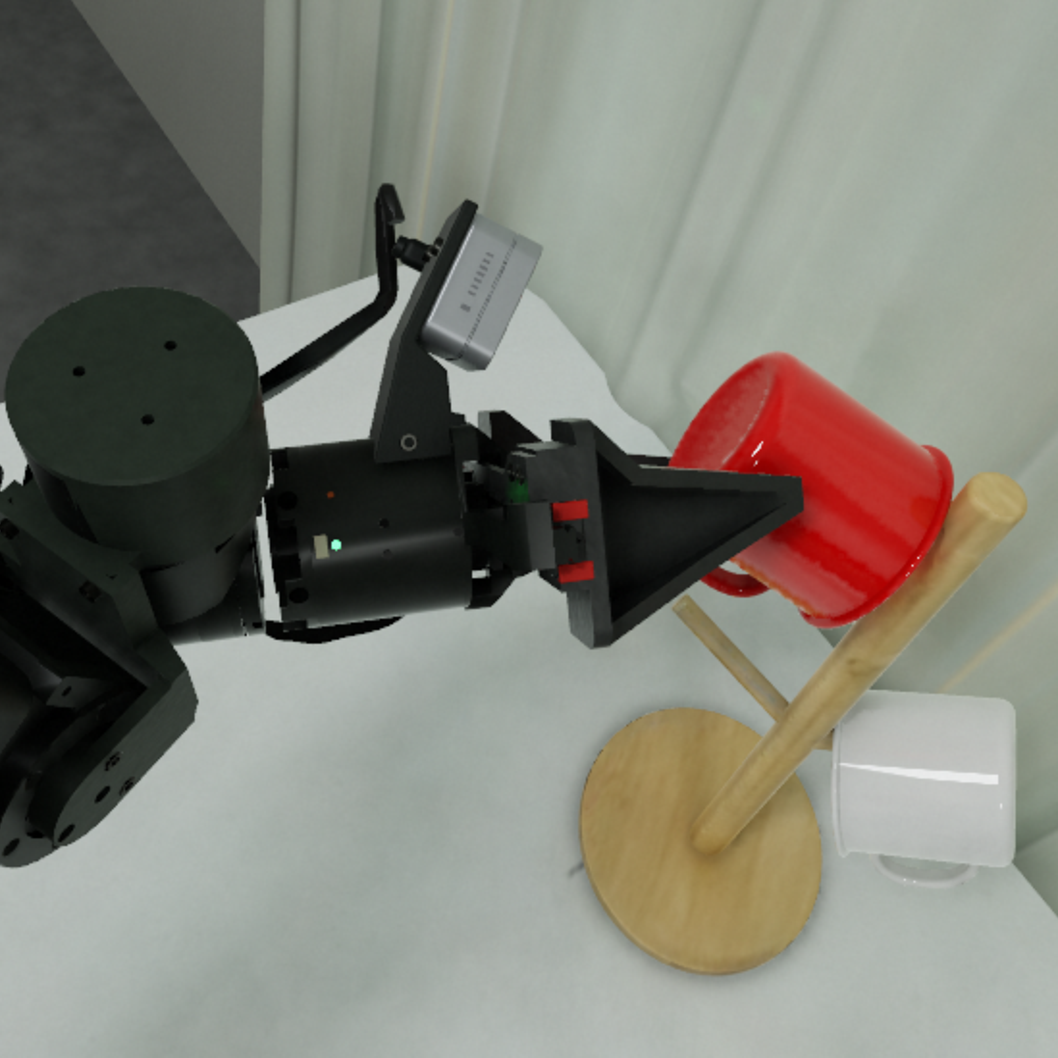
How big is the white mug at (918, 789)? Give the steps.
Real size ≈ 6.8 cm
Edges: (830, 789), (1015, 789)
Apparent size = 1015 - 830 = 185 px
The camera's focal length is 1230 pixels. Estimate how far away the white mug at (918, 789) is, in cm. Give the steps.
Depth = focal length * real size / apparent size = 1230 * 6.8 / 185 = 45.2 cm
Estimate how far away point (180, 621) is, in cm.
35.2
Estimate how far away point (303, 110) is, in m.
1.062
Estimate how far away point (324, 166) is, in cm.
106.7
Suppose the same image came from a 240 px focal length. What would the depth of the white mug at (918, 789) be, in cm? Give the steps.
Depth = focal length * real size / apparent size = 240 * 6.8 / 185 = 8.8 cm
